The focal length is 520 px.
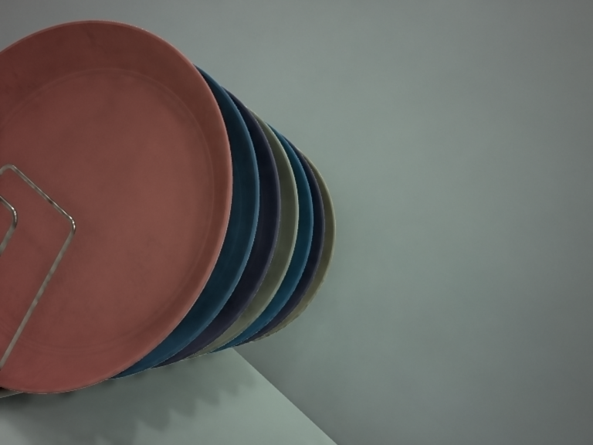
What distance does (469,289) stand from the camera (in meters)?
0.483

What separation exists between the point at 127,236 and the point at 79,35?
12.0 centimetres

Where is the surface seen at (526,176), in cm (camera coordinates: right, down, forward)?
(21.4, -4.3, 48.0)

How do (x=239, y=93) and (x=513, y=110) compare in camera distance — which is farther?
(x=239, y=93)

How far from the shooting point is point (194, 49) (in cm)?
63.1

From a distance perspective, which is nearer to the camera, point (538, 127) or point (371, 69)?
point (538, 127)

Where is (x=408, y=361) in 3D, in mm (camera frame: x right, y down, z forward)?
(107, 132, 493)

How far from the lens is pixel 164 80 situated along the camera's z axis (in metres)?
0.290

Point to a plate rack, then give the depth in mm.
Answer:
(5, 356), 257 mm

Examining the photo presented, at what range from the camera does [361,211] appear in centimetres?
53.0

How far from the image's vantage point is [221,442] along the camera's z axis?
36.1 cm

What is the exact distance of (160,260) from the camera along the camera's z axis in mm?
273

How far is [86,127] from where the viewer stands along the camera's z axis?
0.301m

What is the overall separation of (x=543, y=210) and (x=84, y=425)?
40.8 centimetres

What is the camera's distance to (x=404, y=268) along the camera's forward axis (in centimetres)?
50.6

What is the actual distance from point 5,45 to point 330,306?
23.98 inches

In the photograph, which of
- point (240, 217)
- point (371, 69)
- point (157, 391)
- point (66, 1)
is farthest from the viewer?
point (66, 1)
